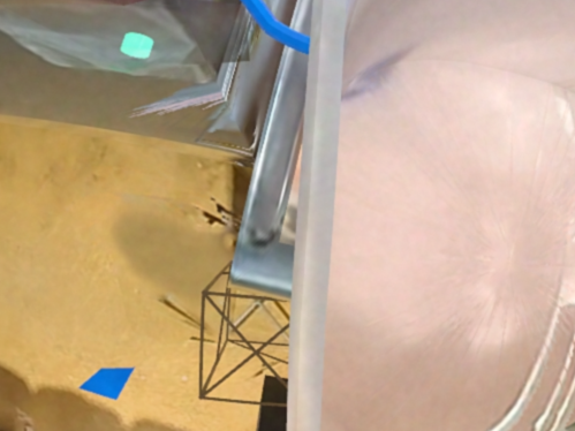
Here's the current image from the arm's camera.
How far does the camera sit from the point at (440, 293) in millimeters? Answer: 236
depth from camera for the wire stand seen at (206, 294)
Report lengths in millimeters. Answer: 695
Q: distance between the point at (388, 338) and the wire stand seen at (206, 294) in millimeters? Answer: 505
What's the camera depth reading for the point at (490, 60) in millimeters? Answer: 234
What distance separates the point at (384, 140) from the camera in millimeters? Answer: 239
Along the viewing direction, how far away is the point at (391, 334) in millimeters? Answer: 234
